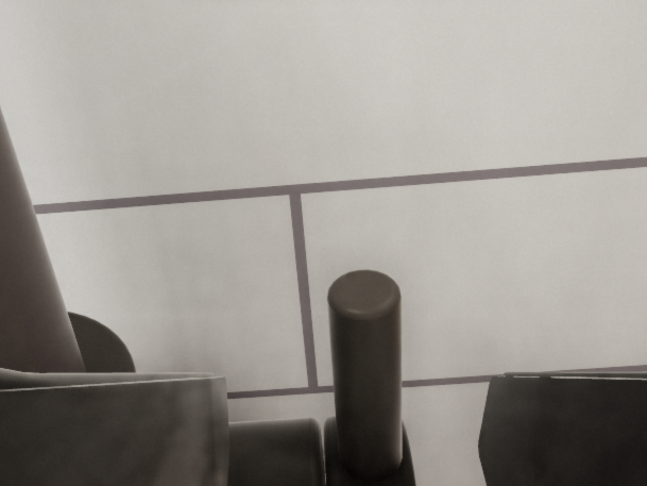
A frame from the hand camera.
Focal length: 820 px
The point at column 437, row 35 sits 0.044 meters from the gripper's fingertips.
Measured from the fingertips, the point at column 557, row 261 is 0.041 meters away.
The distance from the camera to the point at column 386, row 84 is 0.099 meters.
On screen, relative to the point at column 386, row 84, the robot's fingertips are lower.
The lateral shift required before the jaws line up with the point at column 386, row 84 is 0.004 meters right.
